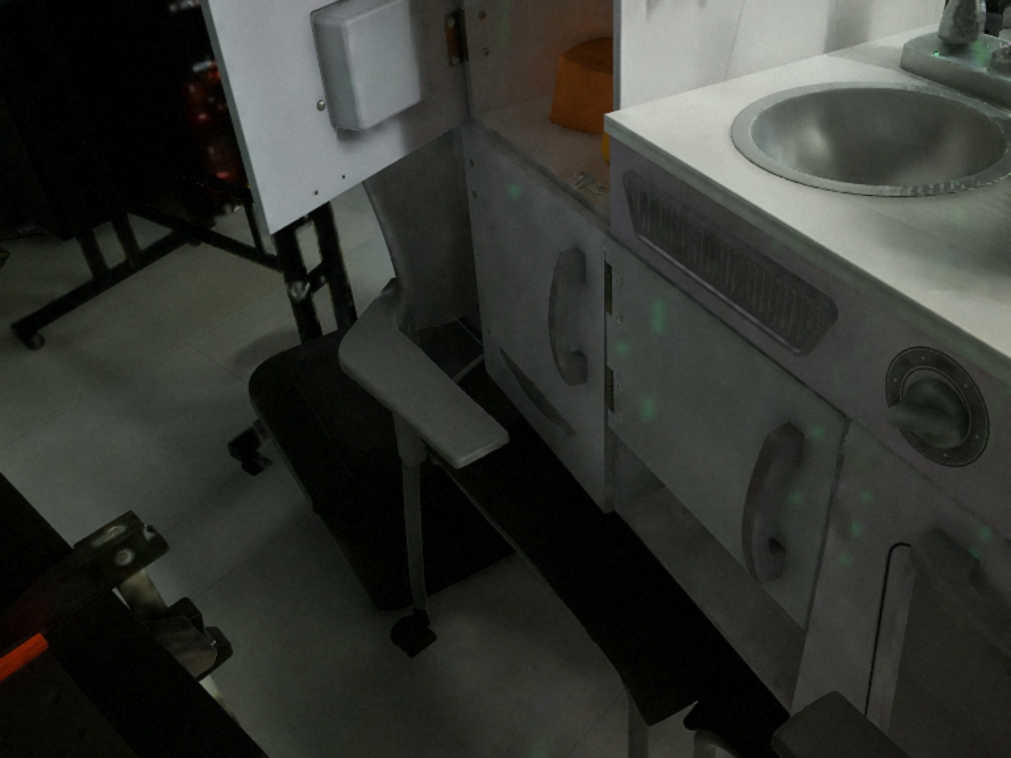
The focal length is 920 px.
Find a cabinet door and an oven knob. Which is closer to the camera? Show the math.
Cabinet door: at (523, 277), depth ≈ 83.1 cm
Oven knob: at (923, 408), depth ≈ 42.1 cm
Comparison: 42.1 < 83.1
Closer: oven knob
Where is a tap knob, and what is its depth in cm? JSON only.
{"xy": [969, 24], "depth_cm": 59.3}
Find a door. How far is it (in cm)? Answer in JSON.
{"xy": [704, 398], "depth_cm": 61.2}
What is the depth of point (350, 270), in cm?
214.7
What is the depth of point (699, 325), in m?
0.586
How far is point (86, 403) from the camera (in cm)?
183.1
